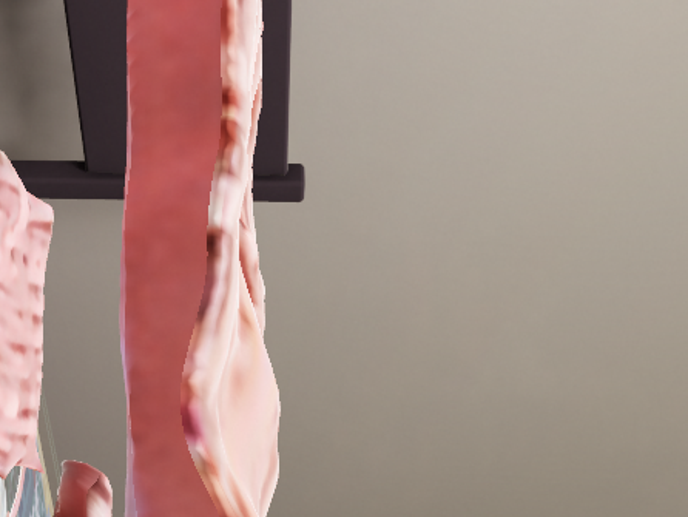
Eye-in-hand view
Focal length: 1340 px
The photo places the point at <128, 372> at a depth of 0.15 meters.
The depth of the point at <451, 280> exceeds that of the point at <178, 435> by 1.73 meters.
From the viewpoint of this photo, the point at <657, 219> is 1.78 meters away.
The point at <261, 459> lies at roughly 0.15 meters from the camera.
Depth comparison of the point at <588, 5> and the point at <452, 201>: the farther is the point at <452, 201>.
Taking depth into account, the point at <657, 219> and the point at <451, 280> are 0.28 meters apart.
